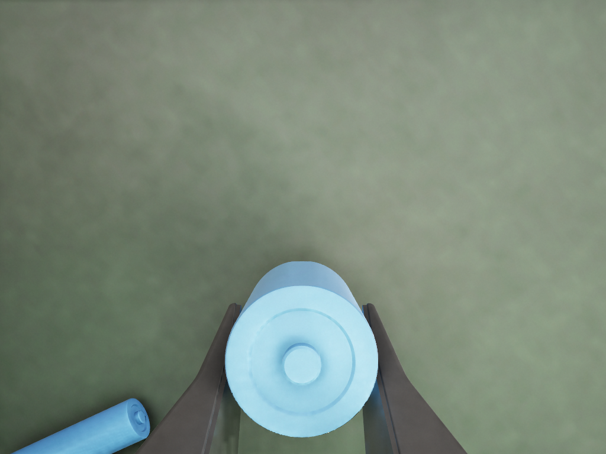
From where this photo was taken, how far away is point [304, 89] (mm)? approx. 206 mm
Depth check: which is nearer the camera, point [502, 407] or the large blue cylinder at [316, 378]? the large blue cylinder at [316, 378]
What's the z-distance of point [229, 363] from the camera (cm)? approx. 13.5 cm
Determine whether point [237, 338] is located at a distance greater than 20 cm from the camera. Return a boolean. false
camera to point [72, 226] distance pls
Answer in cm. approx. 21.6 cm
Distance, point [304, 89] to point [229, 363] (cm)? approx. 10.3 cm
